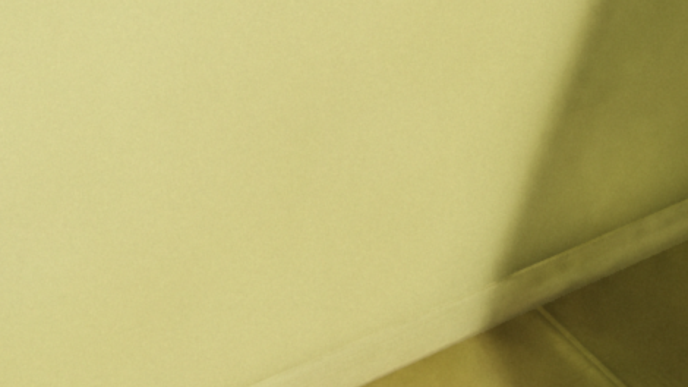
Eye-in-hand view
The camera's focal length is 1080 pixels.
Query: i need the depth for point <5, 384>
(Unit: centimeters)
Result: 89.4 centimetres
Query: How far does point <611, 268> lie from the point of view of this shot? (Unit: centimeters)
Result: 146.0 centimetres
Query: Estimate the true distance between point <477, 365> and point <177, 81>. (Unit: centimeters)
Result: 64.0 centimetres
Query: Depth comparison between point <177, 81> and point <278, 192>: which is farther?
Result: Point <278, 192>
